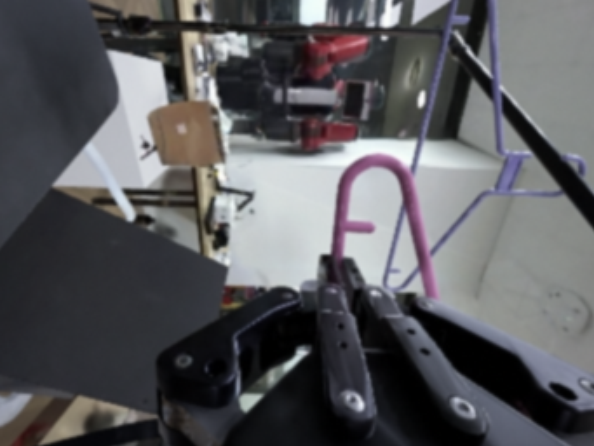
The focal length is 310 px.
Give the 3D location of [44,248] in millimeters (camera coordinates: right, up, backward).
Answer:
(-592, -57, -679)

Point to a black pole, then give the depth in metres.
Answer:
[567,180], 0.380 metres

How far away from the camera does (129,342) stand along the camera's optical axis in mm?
671

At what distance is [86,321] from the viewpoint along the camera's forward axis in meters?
0.643

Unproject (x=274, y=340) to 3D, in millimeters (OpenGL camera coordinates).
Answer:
(-11, -49, -130)

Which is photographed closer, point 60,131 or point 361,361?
point 361,361

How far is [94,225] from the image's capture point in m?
0.789

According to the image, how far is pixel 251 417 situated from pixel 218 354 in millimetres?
20

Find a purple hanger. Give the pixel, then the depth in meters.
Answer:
(502,183), 0.396 meters

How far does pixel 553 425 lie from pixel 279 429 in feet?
0.237

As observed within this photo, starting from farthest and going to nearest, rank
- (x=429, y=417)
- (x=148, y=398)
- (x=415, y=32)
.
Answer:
(x=415, y=32), (x=148, y=398), (x=429, y=417)

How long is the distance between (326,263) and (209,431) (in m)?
0.095

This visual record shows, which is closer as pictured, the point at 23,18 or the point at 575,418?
the point at 575,418

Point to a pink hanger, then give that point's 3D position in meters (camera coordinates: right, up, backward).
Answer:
[345,182], at (0.022, 0.020, -0.154)

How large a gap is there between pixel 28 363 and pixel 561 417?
2.501ft

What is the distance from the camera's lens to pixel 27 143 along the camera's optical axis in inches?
17.87

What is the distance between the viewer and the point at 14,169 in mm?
434

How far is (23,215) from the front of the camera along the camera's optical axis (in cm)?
45.3

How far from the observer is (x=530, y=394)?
91 millimetres

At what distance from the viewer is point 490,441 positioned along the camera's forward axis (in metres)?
0.074
